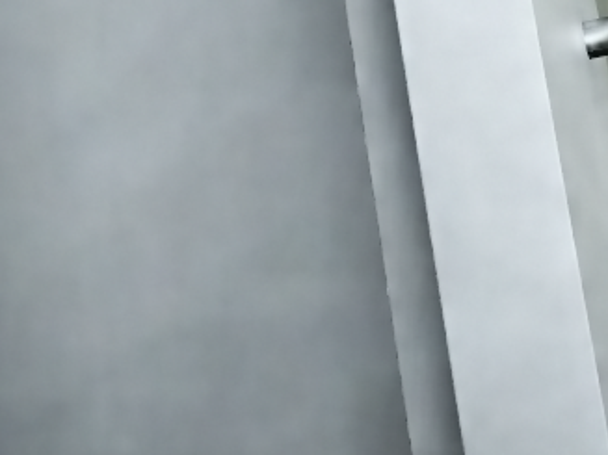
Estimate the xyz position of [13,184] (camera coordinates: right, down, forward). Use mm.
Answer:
(-66, -10, 364)

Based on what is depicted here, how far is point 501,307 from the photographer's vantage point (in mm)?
202

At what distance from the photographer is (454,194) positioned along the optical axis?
8.15 inches

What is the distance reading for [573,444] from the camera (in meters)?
0.20

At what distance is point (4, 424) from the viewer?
354 millimetres

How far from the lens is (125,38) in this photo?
0.36 m

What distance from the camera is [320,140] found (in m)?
0.34

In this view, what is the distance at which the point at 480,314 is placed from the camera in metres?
0.20

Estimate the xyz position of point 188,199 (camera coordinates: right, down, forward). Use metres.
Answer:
(-0.025, -0.006, 0.350)

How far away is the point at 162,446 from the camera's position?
34.2 cm

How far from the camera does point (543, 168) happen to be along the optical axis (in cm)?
20.4
